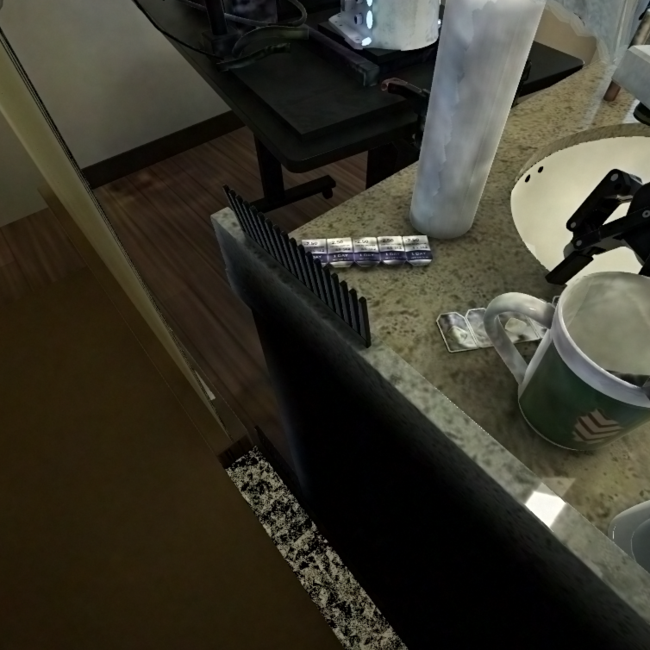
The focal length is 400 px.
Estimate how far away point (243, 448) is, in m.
1.18
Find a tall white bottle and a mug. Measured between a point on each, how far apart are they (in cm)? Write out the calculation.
Tall white bottle: at (490, 22), depth ≈ 28.8 cm
Mug: at (625, 324), depth ≈ 28.4 cm
Gap in the image plane ≈ 23.7 cm
Depth gap = 28.8 - 28.4 = 0.4 cm
Total distance = √(gap in the image plane² + depth gap²) = √(23.7² + 0.4²) = 23.7 cm
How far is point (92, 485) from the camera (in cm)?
109.5
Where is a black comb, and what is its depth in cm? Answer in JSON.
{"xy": [292, 255], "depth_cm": 28.1}
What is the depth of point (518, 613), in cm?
29.9
